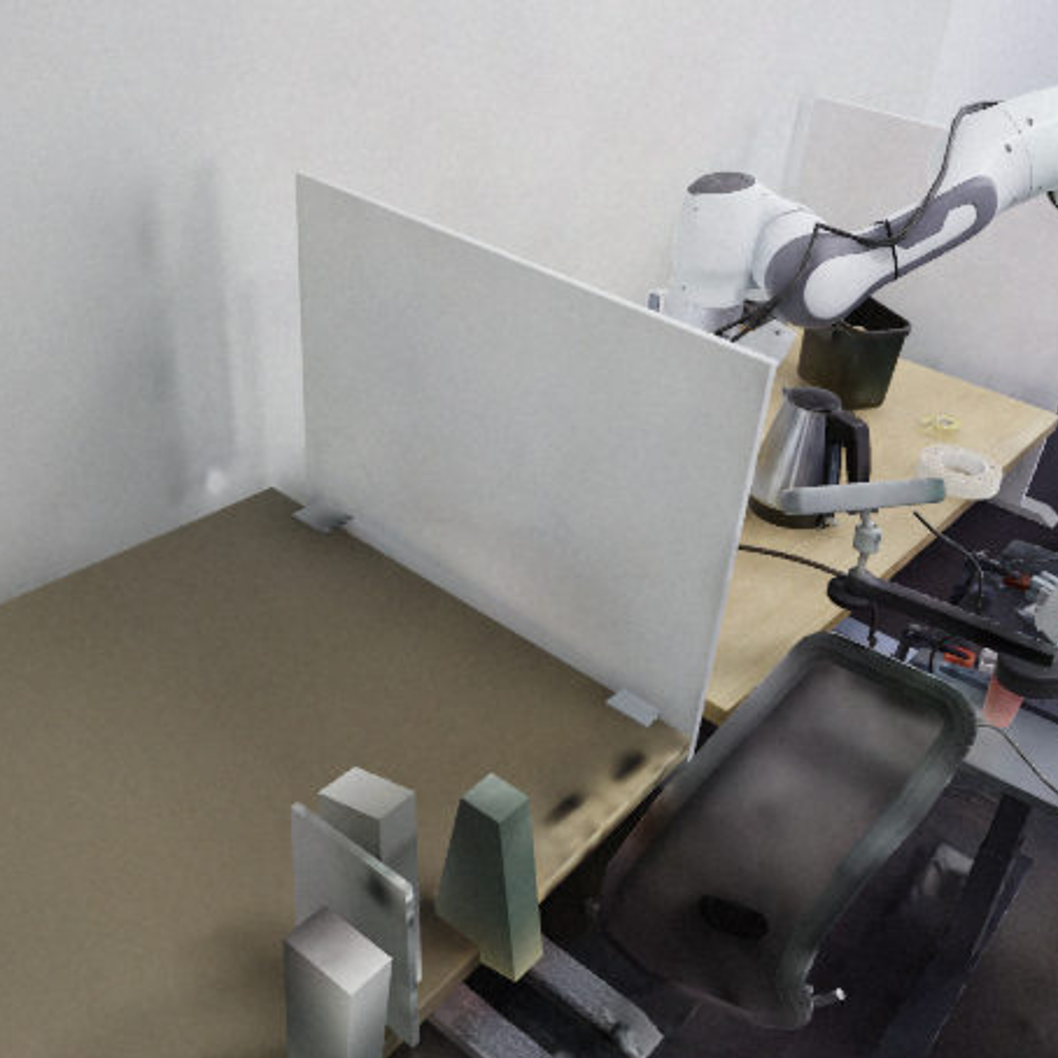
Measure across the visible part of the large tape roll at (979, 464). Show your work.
True size ≈ 13.0 cm
Edge pixels: (917, 461), (999, 481)
Apparent size = √((999 − 917)² + (481 − 461)²) = 84 px
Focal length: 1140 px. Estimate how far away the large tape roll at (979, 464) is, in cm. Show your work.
Distance = focal length × true size / apparent size = 1140 × 13.0 / 84 = 176.4 cm
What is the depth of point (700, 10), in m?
2.138
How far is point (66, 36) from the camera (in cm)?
125.6
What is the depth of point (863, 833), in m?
1.023
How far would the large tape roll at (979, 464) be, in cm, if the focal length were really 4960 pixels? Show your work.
Distance = focal length × true size / apparent size = 4960 × 13.0 / 84 = 767.6 cm
